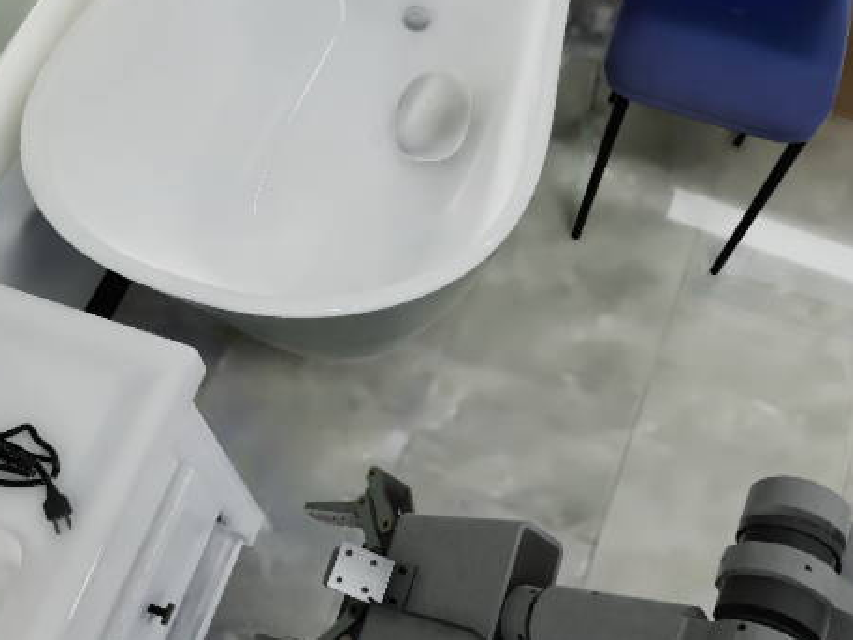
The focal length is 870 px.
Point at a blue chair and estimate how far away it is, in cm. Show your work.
Pixel: (752, 12)
Edges: (619, 7), (841, 69)
Span in the image = sqrt((841 - 619)^2 + (69 - 7)^2) = 230 px
True span: about 38.5 cm
Distance from the camera = focal length * true span / span in the image = 870 * 38.5 / 230 = 145.6 cm
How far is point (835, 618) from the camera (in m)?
0.373
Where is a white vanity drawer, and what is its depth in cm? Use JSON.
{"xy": [173, 528], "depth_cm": 100.1}
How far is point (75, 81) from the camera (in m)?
1.196
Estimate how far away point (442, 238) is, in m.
1.644
